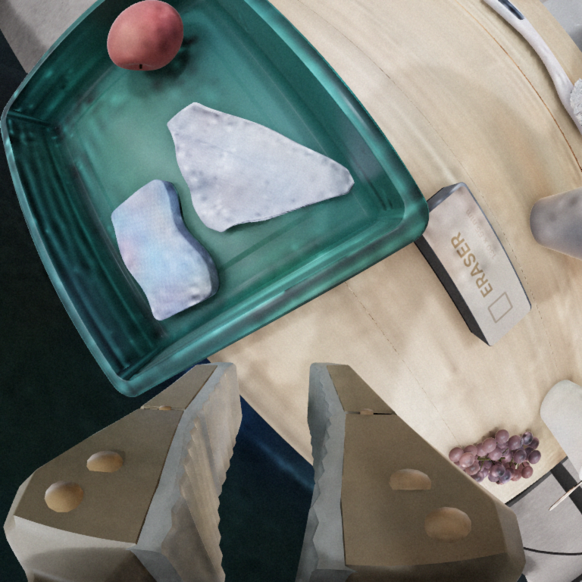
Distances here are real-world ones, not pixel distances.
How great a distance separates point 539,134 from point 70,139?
0.499 metres

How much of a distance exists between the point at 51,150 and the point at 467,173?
1.384 ft

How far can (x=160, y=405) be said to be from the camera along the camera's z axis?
0.224ft

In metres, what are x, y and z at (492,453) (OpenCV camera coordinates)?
(0.225, 0.182, 0.242)

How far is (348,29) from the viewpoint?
19.4 centimetres

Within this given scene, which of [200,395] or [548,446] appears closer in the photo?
[200,395]

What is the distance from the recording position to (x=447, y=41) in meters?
0.184

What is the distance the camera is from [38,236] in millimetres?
182

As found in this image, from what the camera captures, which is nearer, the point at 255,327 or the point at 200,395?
the point at 200,395

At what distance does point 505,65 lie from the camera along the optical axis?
0.591 feet

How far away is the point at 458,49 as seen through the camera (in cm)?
18.5

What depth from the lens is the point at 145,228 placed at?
22.6 centimetres

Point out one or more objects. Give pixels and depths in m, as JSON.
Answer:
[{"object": "dark red grapes", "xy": [498, 474], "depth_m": 0.226}, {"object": "grey cloth", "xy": [255, 173], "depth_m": 0.212}, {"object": "red fruit", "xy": [154, 36], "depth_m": 0.158}, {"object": "rectangular block", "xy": [483, 263], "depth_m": 0.192}, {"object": "kitchen sponge", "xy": [145, 254], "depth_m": 0.231}]

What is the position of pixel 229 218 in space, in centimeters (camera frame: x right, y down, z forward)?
(-4.8, -5.7, 22.4)

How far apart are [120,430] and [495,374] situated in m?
0.323

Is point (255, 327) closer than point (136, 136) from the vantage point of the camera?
Yes

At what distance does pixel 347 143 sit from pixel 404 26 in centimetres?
16.8

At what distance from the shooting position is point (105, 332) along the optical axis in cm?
21.0
